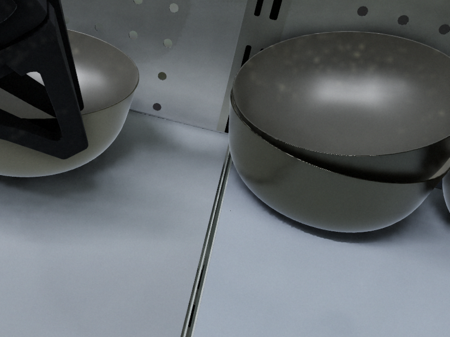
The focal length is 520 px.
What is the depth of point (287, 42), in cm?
33.1
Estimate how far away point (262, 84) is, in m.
0.330
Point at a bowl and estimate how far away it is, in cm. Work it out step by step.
Location: (342, 198)
Endpoints: (229, 143), (419, 204)
Apparent size = √((419 − 229)² + (204 − 143)²) = 200 px
Actual size ≈ 10.1 cm
Depth = focal length × actual size / apparent size = 520 × 10.1 / 200 = 26.3 cm
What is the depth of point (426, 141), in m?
0.289
